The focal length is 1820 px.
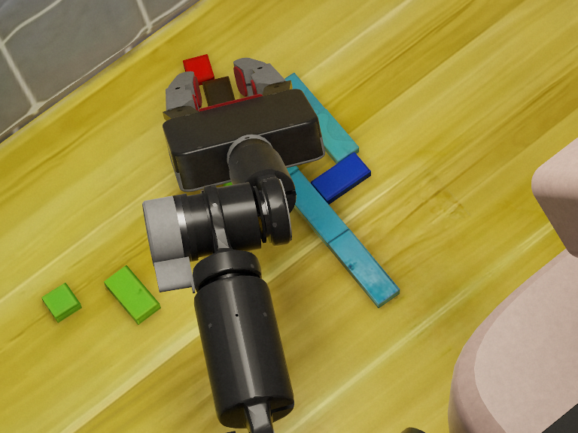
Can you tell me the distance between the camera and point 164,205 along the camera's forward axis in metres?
1.56

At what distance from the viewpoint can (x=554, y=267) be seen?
1.27 m

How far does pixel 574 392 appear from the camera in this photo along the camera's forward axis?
1.23 metres

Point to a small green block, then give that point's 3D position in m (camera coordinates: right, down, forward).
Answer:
[66,302], at (-0.230, 0.089, 1.883)

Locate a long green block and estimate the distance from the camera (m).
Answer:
(145, 304), 1.879 m

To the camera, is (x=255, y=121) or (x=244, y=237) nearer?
(x=244, y=237)

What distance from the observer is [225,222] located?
5.092ft

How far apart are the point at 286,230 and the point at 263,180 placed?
0.167 feet

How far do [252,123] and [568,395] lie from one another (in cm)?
61.0

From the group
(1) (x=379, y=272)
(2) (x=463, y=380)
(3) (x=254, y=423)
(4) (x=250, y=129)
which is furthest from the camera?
(1) (x=379, y=272)

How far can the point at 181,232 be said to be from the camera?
154.8 centimetres

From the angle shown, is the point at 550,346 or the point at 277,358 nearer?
the point at 550,346

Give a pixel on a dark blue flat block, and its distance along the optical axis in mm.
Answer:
(348, 176), 1934 mm

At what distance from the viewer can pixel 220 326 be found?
150.5cm

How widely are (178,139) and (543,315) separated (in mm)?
593

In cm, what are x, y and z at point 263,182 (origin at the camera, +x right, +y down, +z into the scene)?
(-2.2, -3.0, 157.7)

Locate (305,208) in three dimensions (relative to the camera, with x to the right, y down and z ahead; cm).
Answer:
(1.8, -0.8, 192.0)

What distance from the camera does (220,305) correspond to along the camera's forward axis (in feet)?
4.96

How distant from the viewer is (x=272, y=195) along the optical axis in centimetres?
156.0

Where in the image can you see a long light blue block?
(354,264)

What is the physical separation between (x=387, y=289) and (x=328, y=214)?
0.11m
